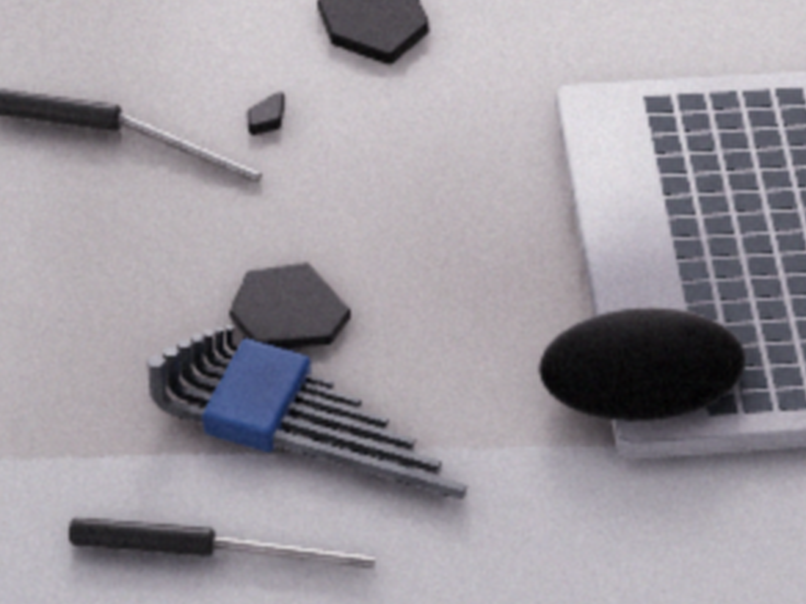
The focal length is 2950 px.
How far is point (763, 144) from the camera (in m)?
1.570
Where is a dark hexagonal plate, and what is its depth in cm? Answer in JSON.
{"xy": [393, 20], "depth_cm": 161.8}
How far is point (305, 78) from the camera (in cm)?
160.3
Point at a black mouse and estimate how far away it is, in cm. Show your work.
Pixel: (594, 381)
Opposite edges: (538, 364), (744, 364)
Size in pixels = 744 - 538 = 206 px
Real size ≈ 10.2 cm
Depth = focal length × real size / size in pixels = 2950 × 10.2 / 206 = 146.1 cm
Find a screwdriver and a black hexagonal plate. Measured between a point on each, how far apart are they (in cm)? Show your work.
Screwdriver: at (136, 539), depth ≈ 140.6 cm
Black hexagonal plate: at (285, 318), depth ≈ 149.5 cm
Gap across the image ≈ 12.7 cm
Depth gap = 149.5 - 140.6 = 8.9 cm
Total distance = √(gap across the image² + depth gap²) = √(12.7² + 8.9²) = 15.5 cm
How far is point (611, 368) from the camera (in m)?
1.442
